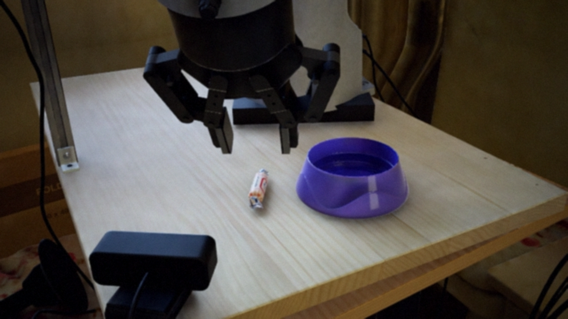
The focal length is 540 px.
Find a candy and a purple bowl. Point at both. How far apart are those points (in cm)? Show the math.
Candy: at (258, 183), depth: about 50.0 cm
Purple bowl: at (349, 180), depth: about 46.1 cm
Difference in the image plane: about 7.9 cm
Depth difference = 50.0 - 46.1 = 3.9 cm
Straight-line distance = sqrt(difference in the image plane^2 + depth difference^2) = sqrt(7.9^2 + 3.9^2) = 8.8 cm
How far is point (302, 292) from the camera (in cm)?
38.6
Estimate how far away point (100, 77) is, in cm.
84.4
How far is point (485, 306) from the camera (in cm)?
82.4
